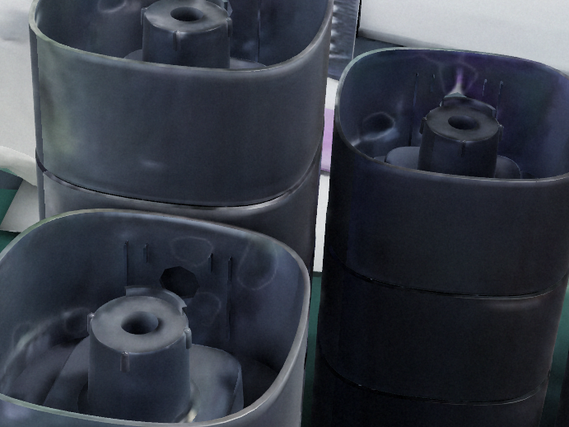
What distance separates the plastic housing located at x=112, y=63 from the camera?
36.1 cm
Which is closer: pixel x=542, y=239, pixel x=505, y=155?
pixel x=542, y=239
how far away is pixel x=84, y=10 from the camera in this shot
42.6 cm
